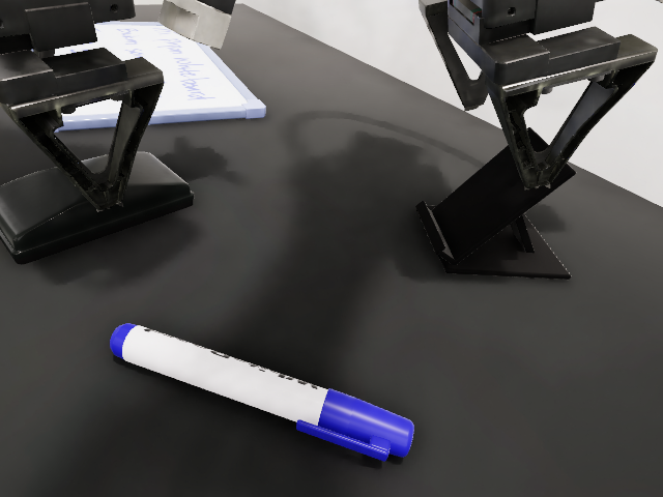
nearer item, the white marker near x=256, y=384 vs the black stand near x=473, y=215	white marker
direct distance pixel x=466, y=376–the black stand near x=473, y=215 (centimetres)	10.9
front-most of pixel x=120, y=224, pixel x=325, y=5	pixel x=120, y=224
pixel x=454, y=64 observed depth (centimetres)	29.8
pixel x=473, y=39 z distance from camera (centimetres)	20.1
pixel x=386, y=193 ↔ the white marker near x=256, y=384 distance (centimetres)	21.0
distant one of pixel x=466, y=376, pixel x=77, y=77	pixel x=466, y=376
